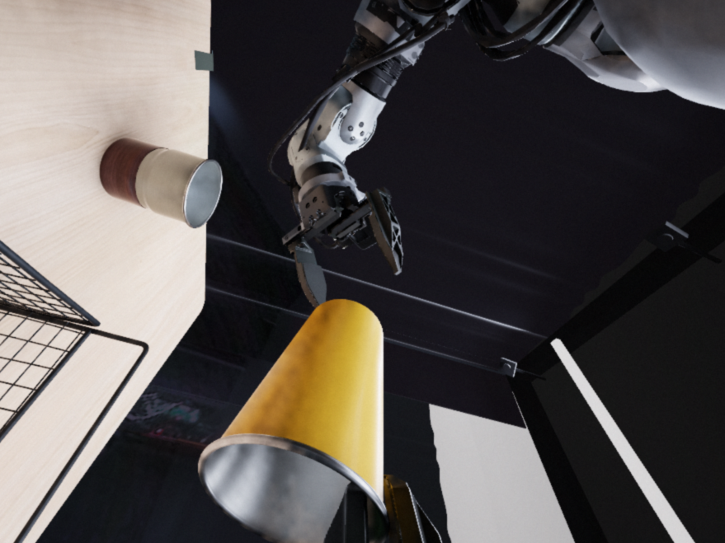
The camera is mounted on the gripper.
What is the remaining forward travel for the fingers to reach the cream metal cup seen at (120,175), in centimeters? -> 9.1
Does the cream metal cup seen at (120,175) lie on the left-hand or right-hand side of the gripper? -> left
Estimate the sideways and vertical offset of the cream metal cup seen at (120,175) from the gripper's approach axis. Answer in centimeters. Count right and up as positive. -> -22.9, 20.0
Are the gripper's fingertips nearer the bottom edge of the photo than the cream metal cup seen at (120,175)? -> yes
